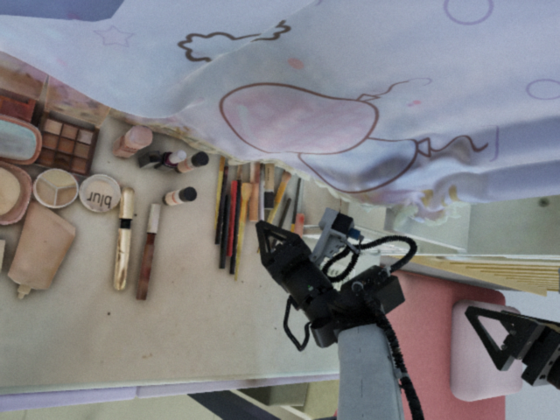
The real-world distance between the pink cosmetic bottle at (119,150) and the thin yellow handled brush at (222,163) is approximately 0.169 m.
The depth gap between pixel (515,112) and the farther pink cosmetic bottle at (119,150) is 0.129 m.
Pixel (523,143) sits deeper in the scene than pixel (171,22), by 0.154 m.
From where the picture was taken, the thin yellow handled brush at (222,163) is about 0.620 m away.
